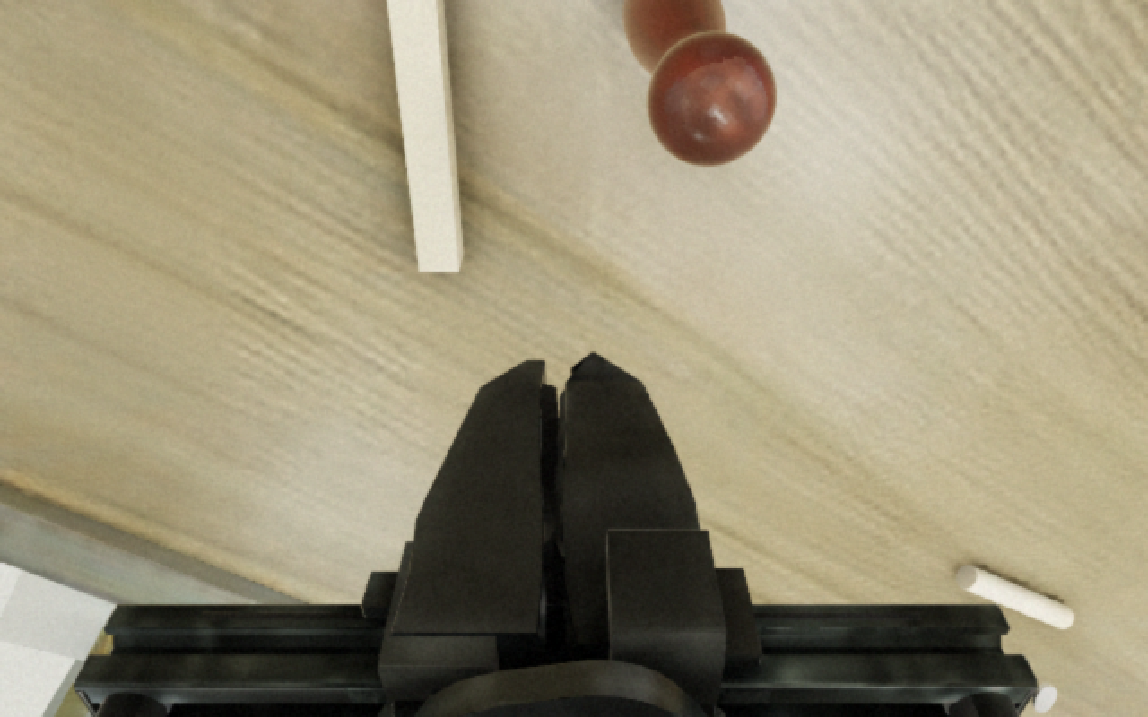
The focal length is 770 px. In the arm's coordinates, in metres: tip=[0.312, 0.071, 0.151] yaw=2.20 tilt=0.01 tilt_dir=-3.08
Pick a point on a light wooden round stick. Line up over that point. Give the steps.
Light wooden round stick: at (971, 578)
Spot straight below the gripper: (563, 197)
Gap right in the picture ≈ 0.138 m
Gap up in the picture ≈ -0.138 m
Picture right, in the arm's axes = (cos(yaw), sin(yaw)) = (cos(2.20), sin(2.20)) = (-0.589, 0.808)
Picture up, in the arm's axes = (-sin(yaw), cos(yaw)) = (-0.808, -0.589)
Move = gap right × picture right + gap up × picture up = 0.138 × (-0.589, 0.808) + (-0.138) × (-0.808, -0.589) = (0.030, 0.193) m
Goal = tip + move = (0.312, 0.071) + (0.030, 0.193) = (0.342, 0.264) m
Length of the move = √(0.030² + 0.193²) = 0.195 m
Already lined up (within 0.02 m)? 0.195 ≥ 0.02, so no
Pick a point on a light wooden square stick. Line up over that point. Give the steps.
Light wooden square stick: at (434, 221)
Spot straight below the gripper: (563, 197)
Gap right in the picture ≈ -0.029 m
Gap up in the picture ≈ -0.001 m
Picture right, in the arm's axes = (cos(yaw), sin(yaw)) = (cos(2.20), sin(2.20)) = (-0.589, 0.808)
Picture up, in the arm's axes = (-sin(yaw), cos(yaw)) = (-0.808, -0.589)
Move = gap right × picture right + gap up × picture up = -0.029 × (-0.589, 0.808) + (-0.001) × (-0.808, -0.589) = (0.018, -0.023) m
Goal = tip + move = (0.312, 0.071) + (0.018, -0.023) = (0.330, 0.048) m
Length of the move = √(0.018² + (-0.023)²) = 0.029 m
Already lined up (within 0.02 m)? 0.029 ≥ 0.02, so no
